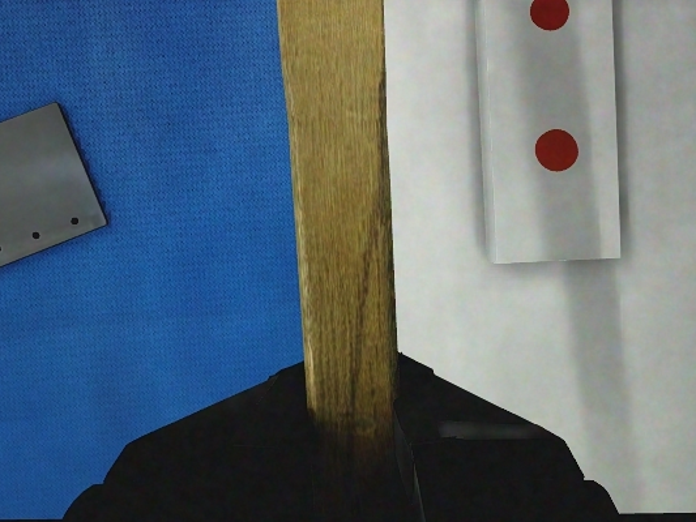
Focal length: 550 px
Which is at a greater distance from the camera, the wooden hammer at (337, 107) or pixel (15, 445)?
pixel (15, 445)
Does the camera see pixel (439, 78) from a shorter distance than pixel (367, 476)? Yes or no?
no
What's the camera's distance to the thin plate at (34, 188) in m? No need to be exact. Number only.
0.27
